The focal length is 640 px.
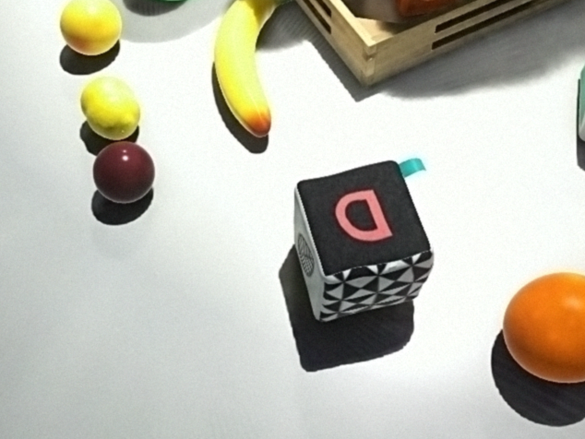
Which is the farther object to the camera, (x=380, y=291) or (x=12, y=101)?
(x=12, y=101)

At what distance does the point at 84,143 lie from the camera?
0.57m

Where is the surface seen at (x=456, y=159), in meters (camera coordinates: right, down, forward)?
(0.134, -0.050, 0.549)

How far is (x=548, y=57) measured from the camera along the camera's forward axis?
60.0 centimetres

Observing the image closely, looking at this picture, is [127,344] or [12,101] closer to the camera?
[127,344]

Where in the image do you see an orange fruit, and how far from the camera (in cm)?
(552, 342), 41.0 cm

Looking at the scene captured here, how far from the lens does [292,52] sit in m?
0.61

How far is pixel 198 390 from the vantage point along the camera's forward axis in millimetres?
457

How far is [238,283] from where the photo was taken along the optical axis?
497 millimetres

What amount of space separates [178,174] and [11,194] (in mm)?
150

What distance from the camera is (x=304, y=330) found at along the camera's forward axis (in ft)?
1.57

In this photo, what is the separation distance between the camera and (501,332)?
475 mm

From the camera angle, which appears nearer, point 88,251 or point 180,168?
point 88,251

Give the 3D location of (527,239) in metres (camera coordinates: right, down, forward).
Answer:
(0.176, 0.014, 0.510)

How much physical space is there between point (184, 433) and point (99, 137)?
276mm

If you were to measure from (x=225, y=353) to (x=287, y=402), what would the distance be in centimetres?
5.6

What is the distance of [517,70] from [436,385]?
30.0cm

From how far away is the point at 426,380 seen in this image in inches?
18.05
